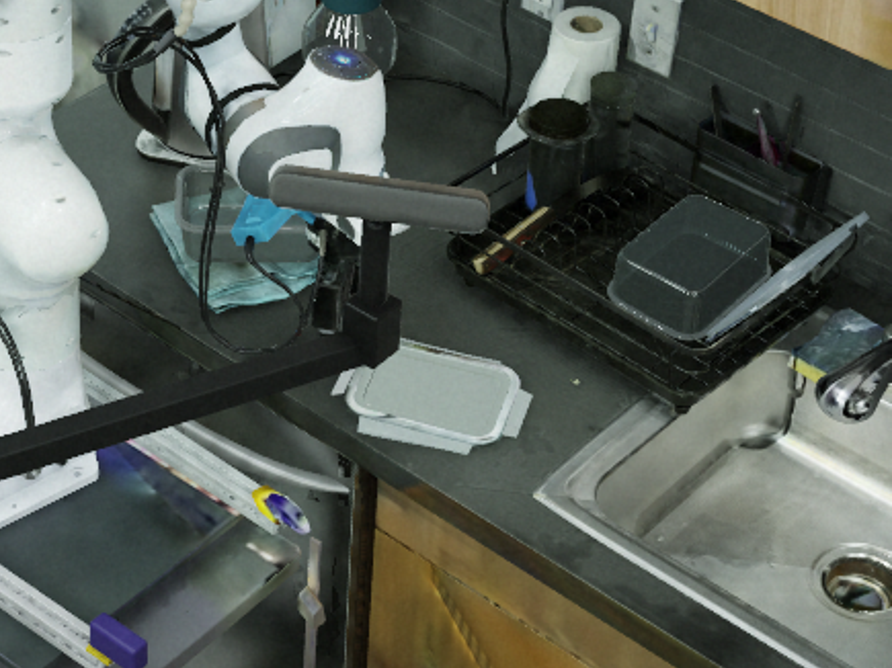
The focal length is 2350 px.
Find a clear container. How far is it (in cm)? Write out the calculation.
Position in the image: (706, 285)
Edges: (653, 223), (730, 311)
Span in the image = sqrt((730 - 653)**2 + (311 - 223)**2) = 117 px
Physical span ~ 13.3 cm
Depth = focal length * physical span / span in the image = 2350 * 13.3 / 117 = 267.1 cm
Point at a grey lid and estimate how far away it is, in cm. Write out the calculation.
Position in the image: (845, 234)
Edges: (710, 342), (854, 233)
Span in the image = sqrt((854 - 710)**2 + (342 - 233)**2) = 181 px
Physical span ~ 19.6 cm
Depth = focal length * physical span / span in the image = 2350 * 19.6 / 181 = 254.5 cm
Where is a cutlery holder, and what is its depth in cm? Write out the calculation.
Position in the image: (724, 158)
Edges: (736, 206), (772, 135)
Span in the image = sqrt((772 - 736)**2 + (206 - 135)**2) = 80 px
Physical span ~ 9.4 cm
Depth = focal length * physical span / span in the image = 2350 * 9.4 / 80 = 276.1 cm
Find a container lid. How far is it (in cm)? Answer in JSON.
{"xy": [448, 400], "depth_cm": 259.9}
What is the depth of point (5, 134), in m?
2.221
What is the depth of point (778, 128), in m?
2.768
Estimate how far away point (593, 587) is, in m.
2.398
